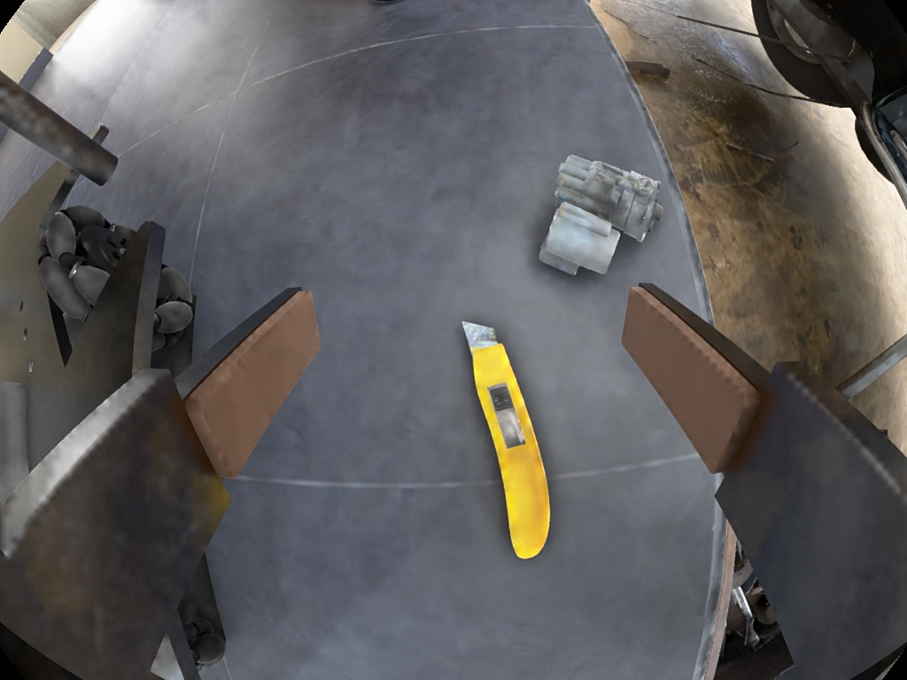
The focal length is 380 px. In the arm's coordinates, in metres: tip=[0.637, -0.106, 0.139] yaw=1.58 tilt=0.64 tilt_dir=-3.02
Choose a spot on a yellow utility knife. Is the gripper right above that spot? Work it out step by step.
Yellow utility knife: pixel (506, 404)
Spot straight below the gripper: (489, 370)
Offset right in the picture ~ 0.009 m
Offset up in the picture ~ -0.019 m
Picture right, in the arm's axes = (cos(yaw), sin(yaw)) = (cos(1.58), sin(1.58)) = (-0.009, 1.000)
Picture up, in the arm's axes = (-sin(yaw), cos(yaw)) = (-1.000, -0.009)
Move = offset right * picture right + offset up * picture up = 0.009 * (-0.009, 1.000) + (-0.019) * (-1.000, -0.009) = (0.019, 0.009) m
Target = tip + move = (0.637, -0.106) + (0.019, 0.009) = (0.656, -0.097) m
Distance to move = sqrt(0.019**2 + 0.009**2) = 0.021 m
Lined up (within 0.02 m)? 0.021 >= 0.02, so no
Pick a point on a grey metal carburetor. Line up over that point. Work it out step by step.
Grey metal carburetor: pixel (608, 196)
Spot straight below the gripper: (489, 370)
Offset right in the picture ~ 0.075 m
Offset up in the picture ~ 0.097 m
Picture right, in the arm's axes = (cos(yaw), sin(yaw)) = (cos(1.58), sin(1.58)) = (-0.009, 1.000)
Picture up, in the arm's axes = (-sin(yaw), cos(yaw)) = (-1.000, -0.009)
Move = offset right * picture right + offset up * picture up = 0.075 * (-0.009, 1.000) + 0.097 * (-1.000, -0.009) = (-0.098, 0.074) m
Target = tip + move = (0.637, -0.106) + (-0.098, 0.074) = (0.539, -0.032) m
Distance to move = sqrt((-0.098)**2 + 0.074**2) = 0.123 m
Lined up already (within 0.02 m)? 0.123 >= 0.02, so no
